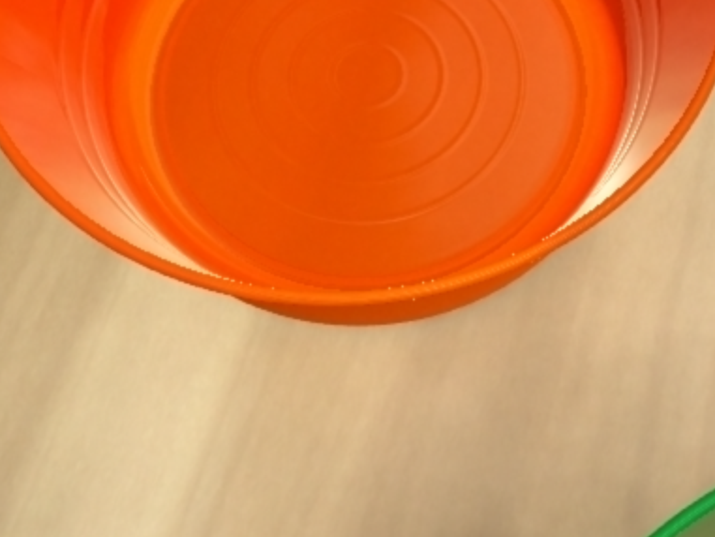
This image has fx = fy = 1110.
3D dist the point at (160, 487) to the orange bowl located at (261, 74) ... 7.6 centimeters.
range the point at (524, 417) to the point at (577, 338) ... 1.7 centimeters.
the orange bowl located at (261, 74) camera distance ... 20.9 centimeters.
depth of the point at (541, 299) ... 19.5 centimeters.
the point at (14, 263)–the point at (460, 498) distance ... 9.0 centimeters.
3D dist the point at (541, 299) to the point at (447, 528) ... 4.2 centimeters.
